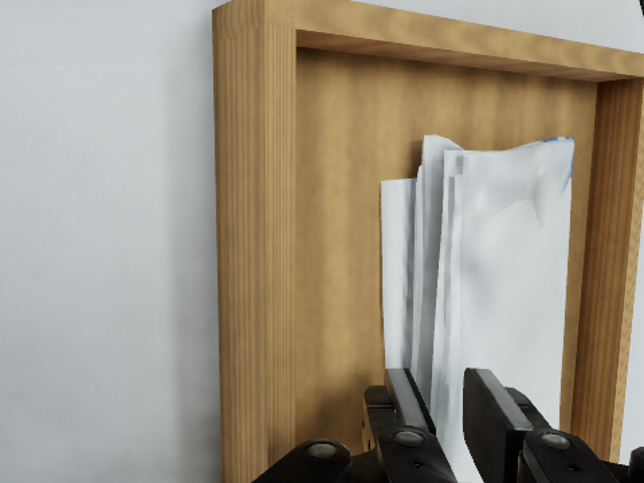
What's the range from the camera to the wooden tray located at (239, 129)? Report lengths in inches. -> 5.2 in
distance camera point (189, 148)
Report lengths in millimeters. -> 140 mm
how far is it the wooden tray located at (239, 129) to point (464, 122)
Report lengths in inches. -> 3.4 in
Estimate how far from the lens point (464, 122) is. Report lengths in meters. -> 0.188 m
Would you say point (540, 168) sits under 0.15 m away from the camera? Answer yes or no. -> No
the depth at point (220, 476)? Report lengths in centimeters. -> 15.8 cm
